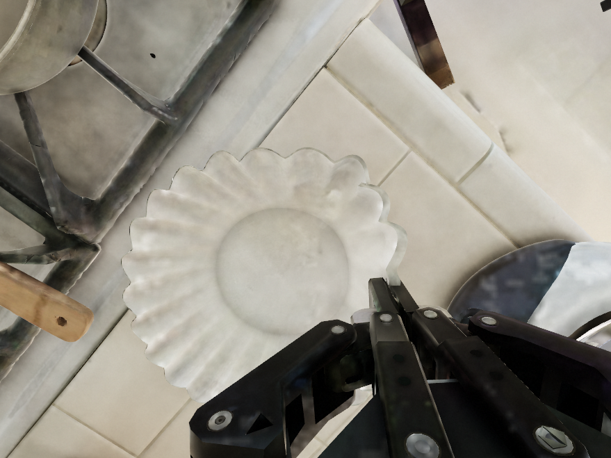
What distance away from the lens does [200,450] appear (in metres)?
0.08

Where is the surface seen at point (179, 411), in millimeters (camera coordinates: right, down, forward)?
(-101, 149, 288)

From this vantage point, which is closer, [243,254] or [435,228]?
[243,254]

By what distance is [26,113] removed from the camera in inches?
8.60

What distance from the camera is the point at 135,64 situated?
261 mm

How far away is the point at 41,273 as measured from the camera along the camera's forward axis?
30.5 centimetres

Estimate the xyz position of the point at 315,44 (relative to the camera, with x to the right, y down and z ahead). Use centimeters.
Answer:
(0.7, -11.8, 21.6)

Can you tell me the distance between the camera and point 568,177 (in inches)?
43.35

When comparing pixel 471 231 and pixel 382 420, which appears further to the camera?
pixel 471 231

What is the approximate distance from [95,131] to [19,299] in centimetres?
13.1

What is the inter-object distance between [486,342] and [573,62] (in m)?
1.33

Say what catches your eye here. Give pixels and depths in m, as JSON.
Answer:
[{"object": "burner grate", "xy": [43, 183], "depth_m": 0.228}, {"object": "wooden utensil", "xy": [64, 322], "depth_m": 0.249}]

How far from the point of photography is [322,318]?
218 millimetres

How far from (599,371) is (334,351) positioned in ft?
0.23

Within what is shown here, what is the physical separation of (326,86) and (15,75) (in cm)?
16.7

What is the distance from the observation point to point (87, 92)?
0.27 meters

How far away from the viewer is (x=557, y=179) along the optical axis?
1.10 metres

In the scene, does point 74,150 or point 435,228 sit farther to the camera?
point 74,150
